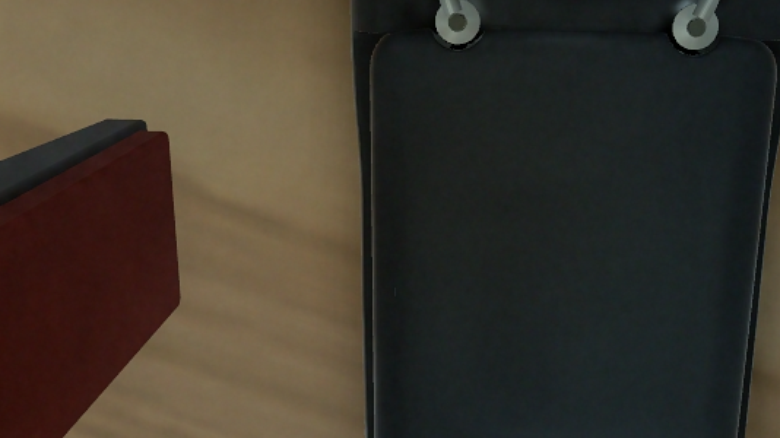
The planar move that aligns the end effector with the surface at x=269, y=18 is 4.2 cm left and 1.8 cm up.
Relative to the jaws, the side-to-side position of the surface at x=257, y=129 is 4.6 cm left.
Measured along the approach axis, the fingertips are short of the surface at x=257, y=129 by 5.8 cm.
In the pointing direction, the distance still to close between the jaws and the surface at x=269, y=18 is 5.8 cm.
